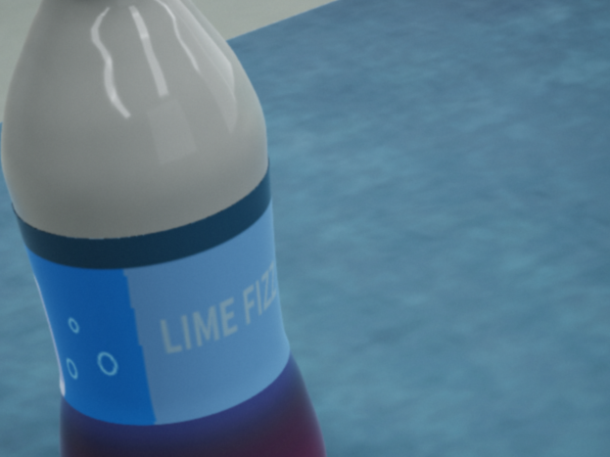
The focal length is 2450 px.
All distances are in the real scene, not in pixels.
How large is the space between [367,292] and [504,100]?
133 millimetres

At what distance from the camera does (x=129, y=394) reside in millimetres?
559

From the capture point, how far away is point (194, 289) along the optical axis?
21.51 inches

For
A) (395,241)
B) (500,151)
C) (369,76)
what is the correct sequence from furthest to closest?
(369,76)
(500,151)
(395,241)

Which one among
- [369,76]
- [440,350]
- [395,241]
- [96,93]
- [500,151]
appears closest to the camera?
[96,93]

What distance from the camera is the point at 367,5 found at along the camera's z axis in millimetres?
900

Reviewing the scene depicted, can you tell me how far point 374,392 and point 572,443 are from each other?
0.061 meters

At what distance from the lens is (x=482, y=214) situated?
28.79 inches

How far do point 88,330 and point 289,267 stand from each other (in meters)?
0.170

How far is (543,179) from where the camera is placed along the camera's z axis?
0.747 meters

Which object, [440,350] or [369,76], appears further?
[369,76]

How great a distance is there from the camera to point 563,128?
2.554 feet

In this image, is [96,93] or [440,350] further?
[440,350]

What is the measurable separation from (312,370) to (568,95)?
18.3 cm

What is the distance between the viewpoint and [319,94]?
83.1 centimetres

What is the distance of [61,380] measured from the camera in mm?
579

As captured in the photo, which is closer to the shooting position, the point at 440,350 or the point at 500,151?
the point at 440,350

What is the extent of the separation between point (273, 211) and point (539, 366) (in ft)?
0.445

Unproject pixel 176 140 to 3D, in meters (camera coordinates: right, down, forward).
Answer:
(-0.028, -0.019, 0.531)

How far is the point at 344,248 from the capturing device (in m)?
0.724

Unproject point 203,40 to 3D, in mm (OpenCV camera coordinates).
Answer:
(-22, -41, 541)

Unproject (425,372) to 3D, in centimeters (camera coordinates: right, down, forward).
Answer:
(3.2, 3.8, 65.1)

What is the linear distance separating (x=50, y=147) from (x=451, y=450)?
0.467 feet
